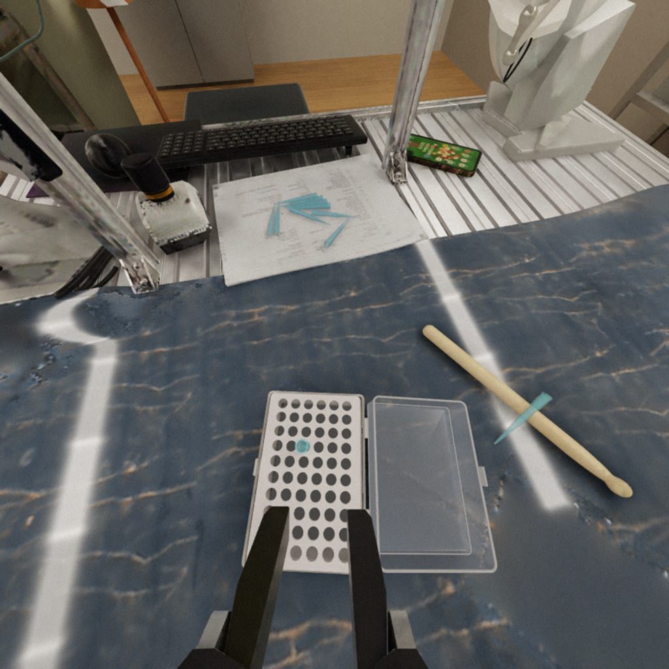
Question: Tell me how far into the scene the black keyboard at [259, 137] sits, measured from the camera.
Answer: approximately 426 mm

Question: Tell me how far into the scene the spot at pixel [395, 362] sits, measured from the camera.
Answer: approximately 274 mm

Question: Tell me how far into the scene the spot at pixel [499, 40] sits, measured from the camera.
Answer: approximately 413 mm

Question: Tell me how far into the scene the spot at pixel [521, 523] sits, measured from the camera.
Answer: approximately 210 mm

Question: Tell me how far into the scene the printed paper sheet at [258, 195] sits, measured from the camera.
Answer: approximately 398 mm

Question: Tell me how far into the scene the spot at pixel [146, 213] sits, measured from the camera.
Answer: approximately 301 mm

